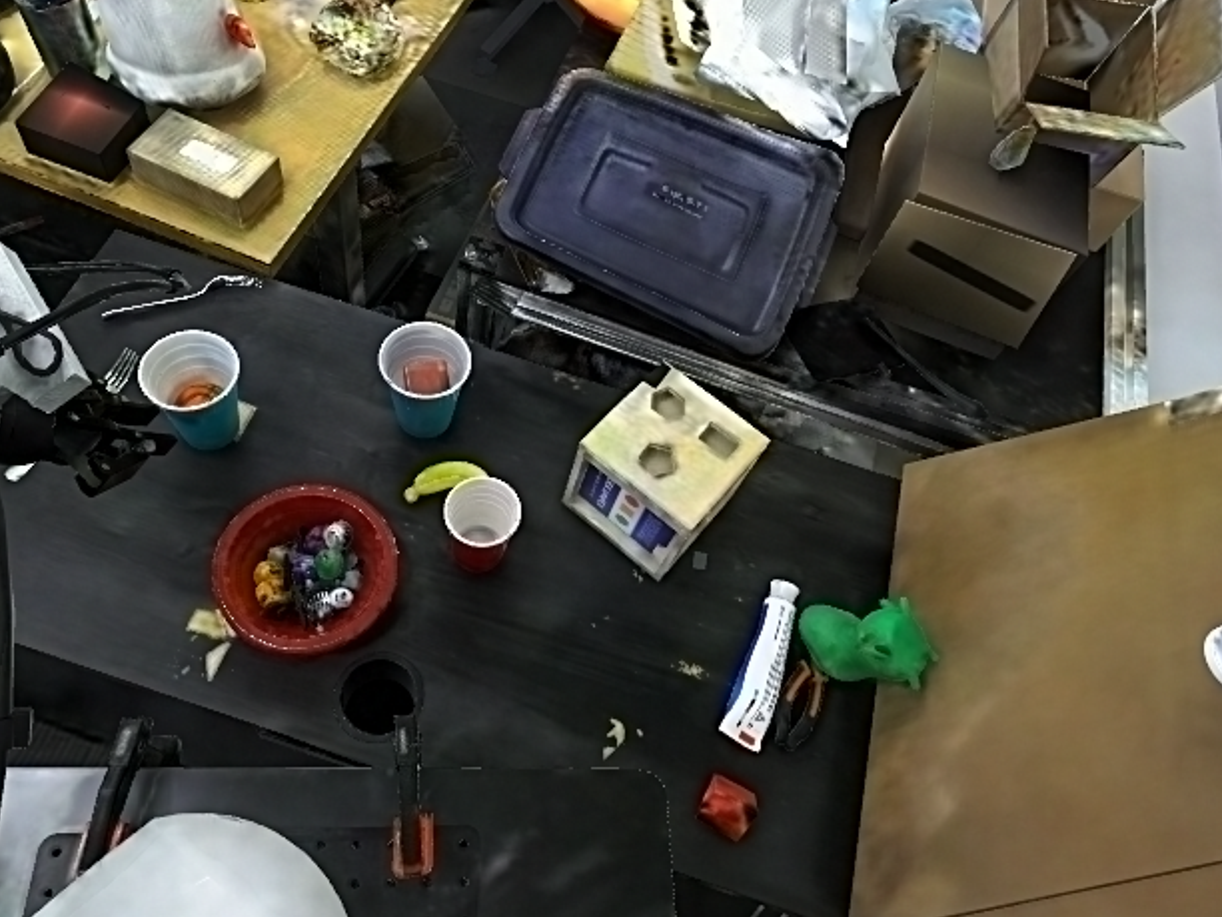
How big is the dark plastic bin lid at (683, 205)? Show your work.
Real size ≈ 39.6 cm
Opposite edges: (519, 123), (820, 273)
Size in pixels = √((820 − 519)² + (273 − 123)²) = 336 px
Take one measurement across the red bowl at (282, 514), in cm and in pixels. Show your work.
Real size ≈ 17.9 cm
Opposite edges: (211, 570), (398, 570)
Size in pixels = 398 − 211 = 187 px
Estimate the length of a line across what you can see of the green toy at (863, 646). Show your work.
Real size ≈ 11.3 cm
Opposite edges: (809, 652), (926, 641)
Size in pixels = √((926 − 809)² + (652 − 641)²) = 118 px
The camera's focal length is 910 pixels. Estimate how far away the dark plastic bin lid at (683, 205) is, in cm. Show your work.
Distance from the camera = focal length × real size / size in pixels = 910 × 39.6 / 336 = 107.2 cm
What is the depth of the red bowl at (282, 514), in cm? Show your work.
Distance from the camera = focal length × real size / size in pixels = 910 × 17.9 / 187 = 87.1 cm
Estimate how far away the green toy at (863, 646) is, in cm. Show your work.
Distance from the camera = focal length × real size / size in pixels = 910 × 11.3 / 118 = 87.1 cm
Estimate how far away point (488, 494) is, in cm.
93.7
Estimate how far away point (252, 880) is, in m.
0.283
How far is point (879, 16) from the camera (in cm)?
111.0
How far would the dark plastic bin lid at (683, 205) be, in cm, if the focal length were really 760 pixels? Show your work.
Distance from the camera = focal length × real size / size in pixels = 760 × 39.6 / 336 = 89.6 cm
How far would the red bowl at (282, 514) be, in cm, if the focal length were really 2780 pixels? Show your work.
Distance from the camera = focal length × real size / size in pixels = 2780 × 17.9 / 187 = 266.1 cm
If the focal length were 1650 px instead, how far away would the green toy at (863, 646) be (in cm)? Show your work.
Distance from the camera = focal length × real size / size in pixels = 1650 × 11.3 / 118 = 158.0 cm
